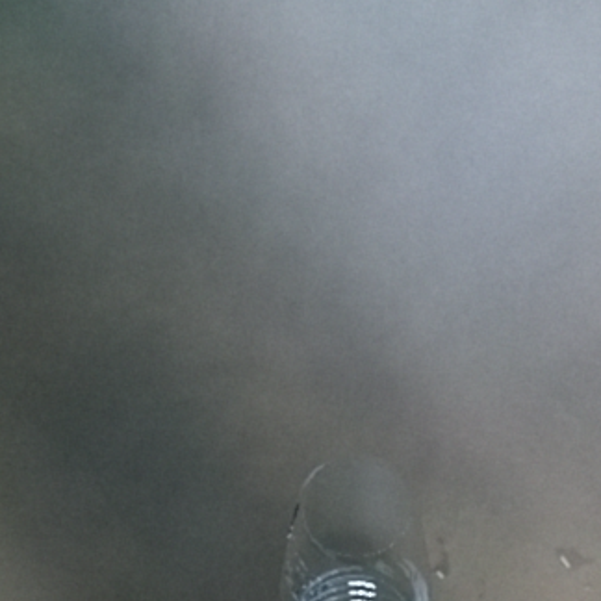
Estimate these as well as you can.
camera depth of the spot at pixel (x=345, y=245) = 0.29 meters
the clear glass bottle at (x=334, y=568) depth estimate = 0.18 meters
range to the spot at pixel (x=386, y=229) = 0.28 meters
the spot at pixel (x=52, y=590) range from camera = 0.34 meters
